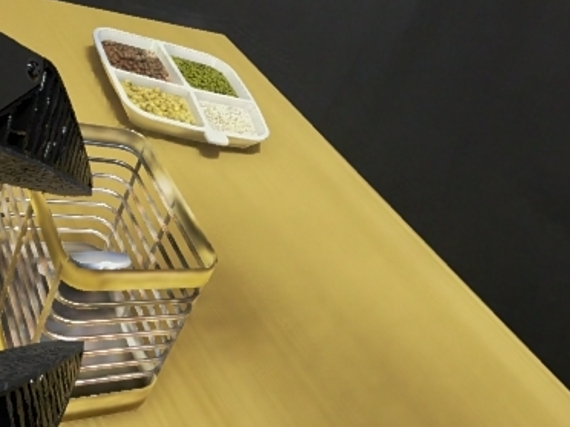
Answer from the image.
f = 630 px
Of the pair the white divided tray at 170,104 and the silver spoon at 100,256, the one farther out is the white divided tray.
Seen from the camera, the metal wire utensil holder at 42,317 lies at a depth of 26.3 cm.
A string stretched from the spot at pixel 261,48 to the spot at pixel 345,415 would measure 76.7 cm.
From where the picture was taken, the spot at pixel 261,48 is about 104.6 cm away.
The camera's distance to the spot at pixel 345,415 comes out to 39.8 cm.
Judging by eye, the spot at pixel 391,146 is 122.8 cm from the camera.
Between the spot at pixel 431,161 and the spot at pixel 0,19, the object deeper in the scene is the spot at pixel 431,161.
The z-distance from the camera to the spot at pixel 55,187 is 18.0 cm.
